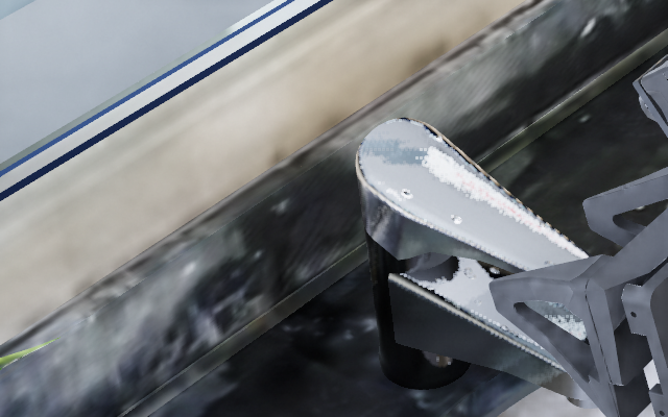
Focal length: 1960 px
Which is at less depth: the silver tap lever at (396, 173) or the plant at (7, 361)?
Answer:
The plant
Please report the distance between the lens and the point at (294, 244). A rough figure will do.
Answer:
About 95 cm
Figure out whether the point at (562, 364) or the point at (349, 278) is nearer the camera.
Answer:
The point at (562, 364)
